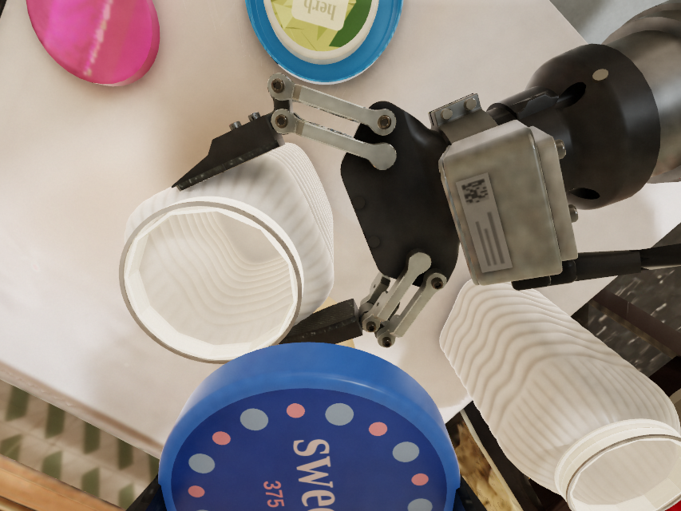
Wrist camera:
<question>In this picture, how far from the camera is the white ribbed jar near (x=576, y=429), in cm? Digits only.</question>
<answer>22</answer>
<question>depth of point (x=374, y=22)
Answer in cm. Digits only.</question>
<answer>29</answer>
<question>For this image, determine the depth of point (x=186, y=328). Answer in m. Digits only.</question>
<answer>0.20</answer>
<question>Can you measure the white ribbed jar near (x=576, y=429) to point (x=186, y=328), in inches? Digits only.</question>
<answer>10</answer>
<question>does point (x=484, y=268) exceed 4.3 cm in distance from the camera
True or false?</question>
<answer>true</answer>
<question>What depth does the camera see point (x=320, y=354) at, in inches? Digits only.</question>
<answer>3</answer>
